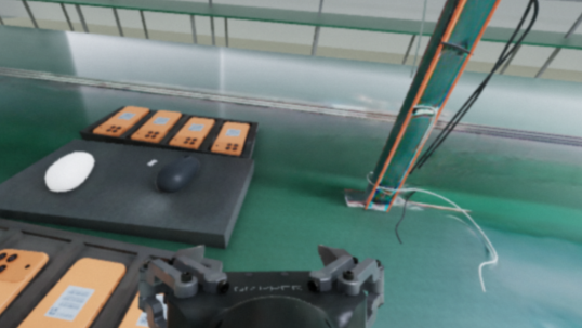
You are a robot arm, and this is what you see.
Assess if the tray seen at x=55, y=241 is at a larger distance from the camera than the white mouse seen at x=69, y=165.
no
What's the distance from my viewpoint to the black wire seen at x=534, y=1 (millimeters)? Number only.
306
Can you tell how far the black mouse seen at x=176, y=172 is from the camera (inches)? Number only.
16.9
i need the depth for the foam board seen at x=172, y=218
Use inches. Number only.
15.1
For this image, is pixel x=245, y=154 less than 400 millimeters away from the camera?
no
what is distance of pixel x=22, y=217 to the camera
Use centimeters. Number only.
37.3
